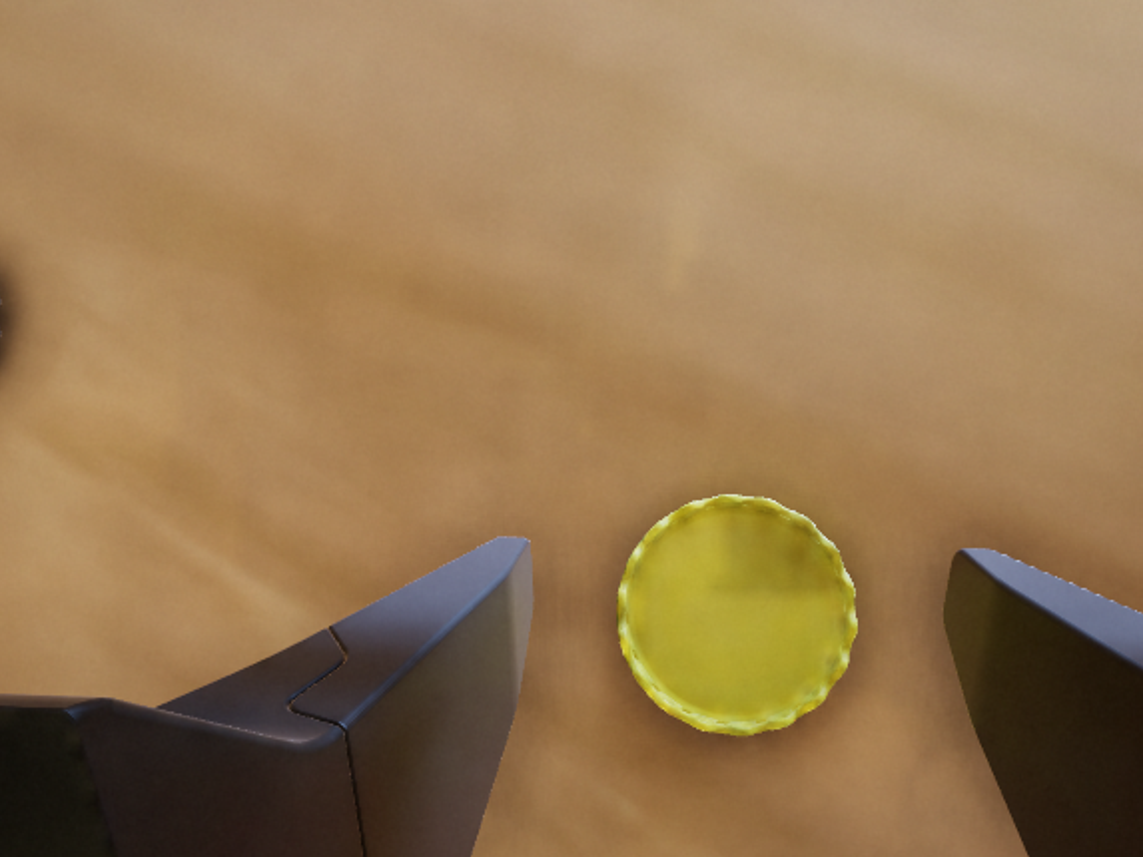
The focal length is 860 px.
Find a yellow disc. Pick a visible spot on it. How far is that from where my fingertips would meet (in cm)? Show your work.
Where the fingertips would meet: pixel (736, 584), depth ~ 10.9 cm
Yellow disc: pixel (753, 662), depth ~ 11.6 cm
Ahead = object depth - fingertip depth = 11.6 - 10.9 = 0.7 cm
Right of the fingertips ~ 0.3 cm
Down from the fingertips ~ 1.1 cm
Distance = sqrt(ahead**2 + right**2 + down**2) = sqrt(0.7**2 + 0.3**2 + 1.1**2) = 1.3 cm
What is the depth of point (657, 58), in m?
0.13
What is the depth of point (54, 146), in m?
0.14
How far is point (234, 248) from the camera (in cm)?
13.3
